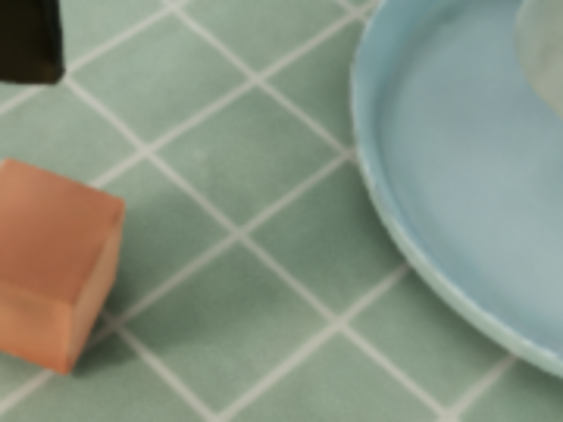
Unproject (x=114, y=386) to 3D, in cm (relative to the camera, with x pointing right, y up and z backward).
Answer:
(-4.3, -4.5, -34.1)

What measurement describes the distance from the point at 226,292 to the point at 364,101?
73 millimetres

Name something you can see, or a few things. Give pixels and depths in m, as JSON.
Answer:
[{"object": "orange cube", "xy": [54, 276], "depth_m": 0.318}]

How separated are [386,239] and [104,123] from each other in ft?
0.294

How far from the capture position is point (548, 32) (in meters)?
0.363

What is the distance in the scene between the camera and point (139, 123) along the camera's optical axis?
0.395m

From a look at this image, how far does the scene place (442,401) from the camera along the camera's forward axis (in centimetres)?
35.2

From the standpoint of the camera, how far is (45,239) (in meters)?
0.324

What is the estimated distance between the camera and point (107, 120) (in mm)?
394

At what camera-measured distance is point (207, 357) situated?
1.151 ft

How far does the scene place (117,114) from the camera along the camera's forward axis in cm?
39.6

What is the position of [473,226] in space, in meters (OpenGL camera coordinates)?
(0.055, -0.004, -0.384)

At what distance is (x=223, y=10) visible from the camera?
429 mm
